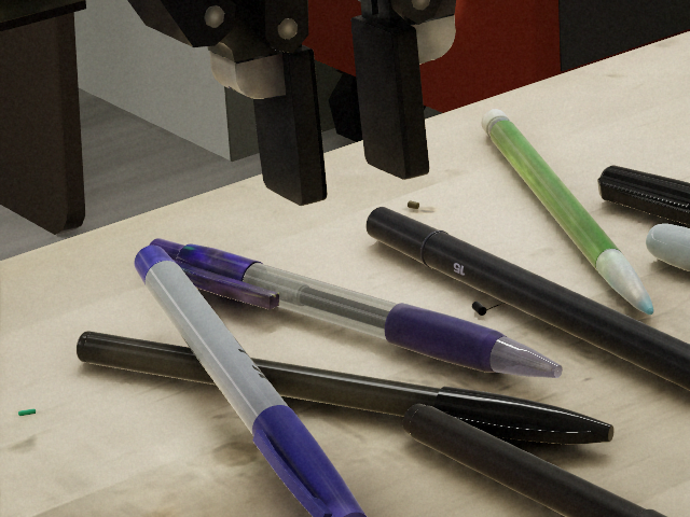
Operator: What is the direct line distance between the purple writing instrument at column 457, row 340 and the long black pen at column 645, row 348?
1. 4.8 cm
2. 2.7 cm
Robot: 1
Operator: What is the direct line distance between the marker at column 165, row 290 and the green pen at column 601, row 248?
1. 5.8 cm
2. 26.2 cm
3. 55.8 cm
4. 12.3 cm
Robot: 4
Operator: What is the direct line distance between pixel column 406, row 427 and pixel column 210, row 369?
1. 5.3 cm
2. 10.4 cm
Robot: 1
